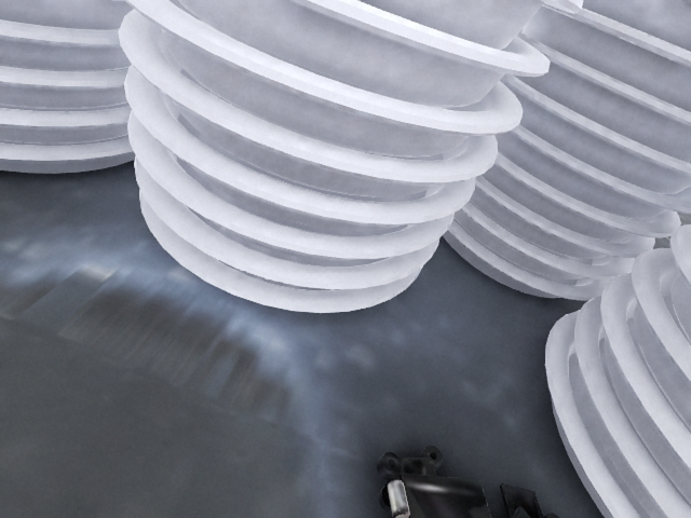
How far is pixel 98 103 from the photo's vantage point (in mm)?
197

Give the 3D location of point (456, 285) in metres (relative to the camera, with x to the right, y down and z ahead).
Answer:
(0.079, 0.019, 0.251)

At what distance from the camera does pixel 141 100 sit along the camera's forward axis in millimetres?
137

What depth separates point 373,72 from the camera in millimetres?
109

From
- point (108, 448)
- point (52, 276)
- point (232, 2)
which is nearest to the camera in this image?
point (232, 2)

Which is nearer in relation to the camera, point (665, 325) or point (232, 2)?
point (232, 2)

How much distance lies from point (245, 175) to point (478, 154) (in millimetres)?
98

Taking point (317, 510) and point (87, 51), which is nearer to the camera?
point (317, 510)

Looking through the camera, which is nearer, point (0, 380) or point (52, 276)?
point (0, 380)

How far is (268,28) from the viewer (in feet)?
0.337

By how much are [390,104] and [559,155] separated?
14.2cm

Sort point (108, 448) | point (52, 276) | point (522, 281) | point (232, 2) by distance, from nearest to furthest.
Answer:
point (232, 2), point (108, 448), point (52, 276), point (522, 281)

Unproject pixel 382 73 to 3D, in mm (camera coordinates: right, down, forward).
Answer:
(12, -57, 109)

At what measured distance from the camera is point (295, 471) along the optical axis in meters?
0.137

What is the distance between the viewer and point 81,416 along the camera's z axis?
12.9 centimetres

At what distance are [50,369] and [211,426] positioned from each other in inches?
2.58

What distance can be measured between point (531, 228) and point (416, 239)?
4.63 inches

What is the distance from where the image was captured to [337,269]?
0.161m

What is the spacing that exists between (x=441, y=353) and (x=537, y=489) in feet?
0.241

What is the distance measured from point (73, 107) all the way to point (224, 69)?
135 mm

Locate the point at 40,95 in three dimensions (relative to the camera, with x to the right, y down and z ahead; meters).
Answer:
(-0.153, -0.082, 0.177)

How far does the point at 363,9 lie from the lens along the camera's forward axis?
8.5 centimetres

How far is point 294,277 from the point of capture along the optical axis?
5.89 inches
